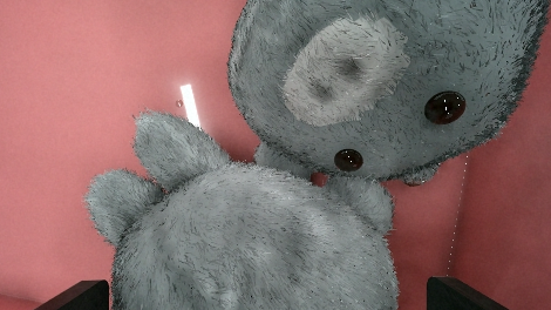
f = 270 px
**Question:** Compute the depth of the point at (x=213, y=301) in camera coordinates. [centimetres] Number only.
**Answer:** 6.1

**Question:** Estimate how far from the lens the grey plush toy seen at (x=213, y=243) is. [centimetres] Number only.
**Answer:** 6.7

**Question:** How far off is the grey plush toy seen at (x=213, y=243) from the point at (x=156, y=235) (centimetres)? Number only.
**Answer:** 1.8

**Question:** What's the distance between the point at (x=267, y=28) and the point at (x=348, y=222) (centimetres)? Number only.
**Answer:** 6.2

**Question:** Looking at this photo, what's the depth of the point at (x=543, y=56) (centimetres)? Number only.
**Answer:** 11.3

